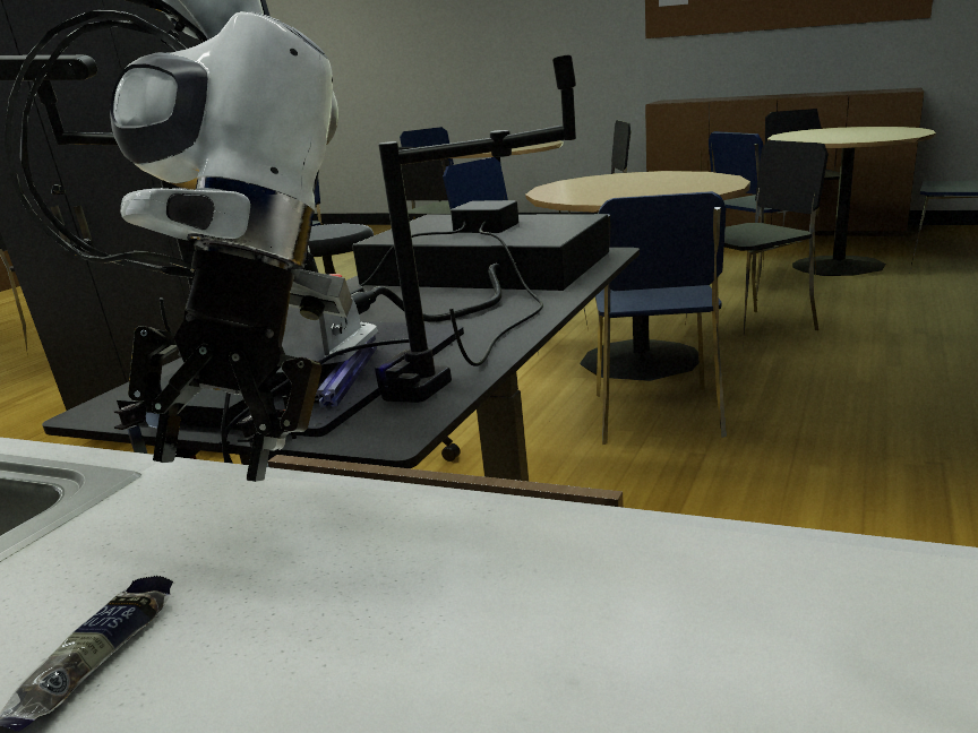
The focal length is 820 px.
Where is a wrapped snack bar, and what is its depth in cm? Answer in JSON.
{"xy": [49, 689], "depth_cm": 52.9}
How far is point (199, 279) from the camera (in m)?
0.618
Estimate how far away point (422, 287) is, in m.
1.765
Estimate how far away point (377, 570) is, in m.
0.663
